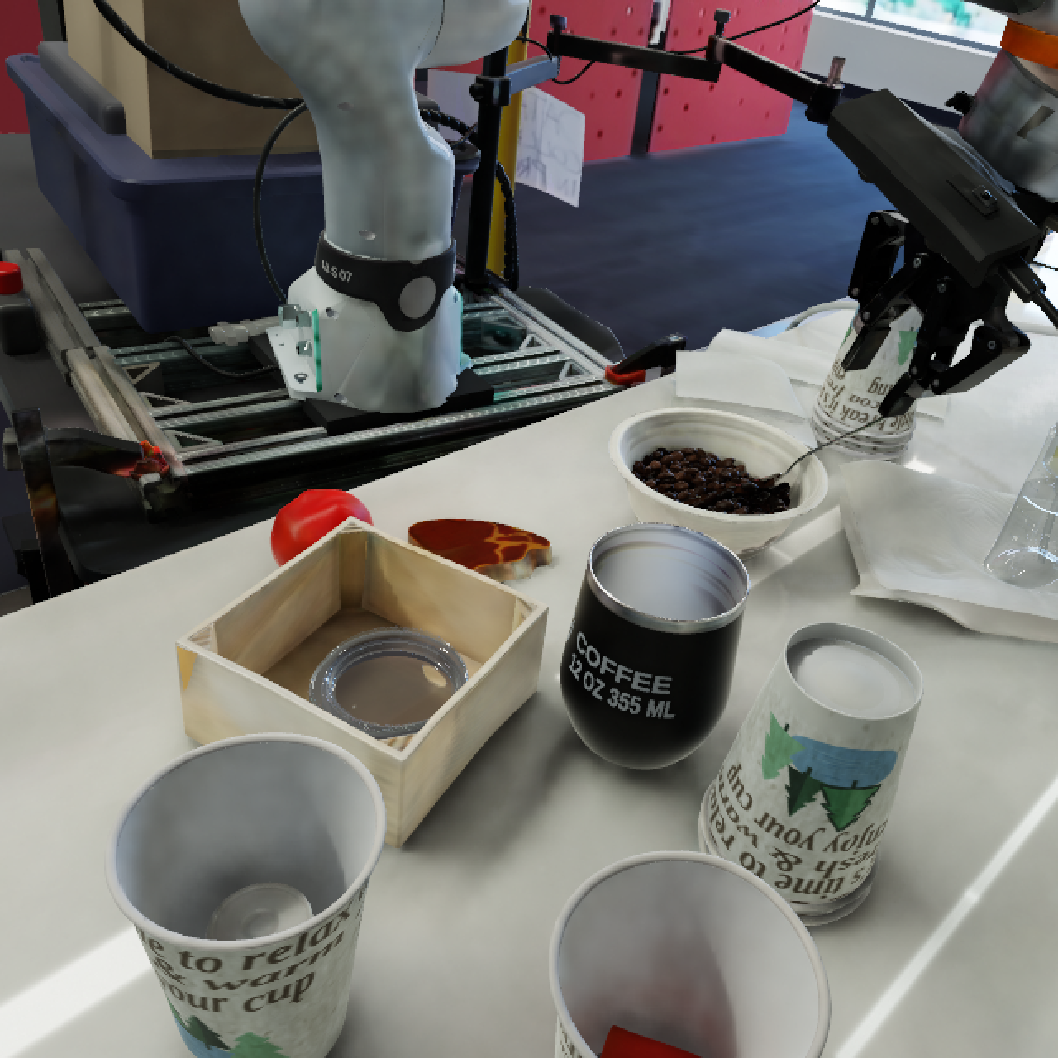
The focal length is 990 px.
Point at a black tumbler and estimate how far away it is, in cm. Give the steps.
Location: (665, 576)
Edges: (627, 766), (676, 525)
Span in the image = √((676 − 627)² + (766 − 525)²) = 246 px
True span ≈ 12.5 cm
Distance = focal length × true span ÷ span in the image = 990 × 12.5 ÷ 246 = 50.3 cm
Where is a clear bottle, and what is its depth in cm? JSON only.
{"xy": [1020, 562], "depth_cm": 70.0}
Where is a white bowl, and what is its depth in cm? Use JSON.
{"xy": [701, 427], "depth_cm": 75.9}
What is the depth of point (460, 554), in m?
0.64
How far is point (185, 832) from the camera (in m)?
0.36
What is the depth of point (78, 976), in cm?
39.8
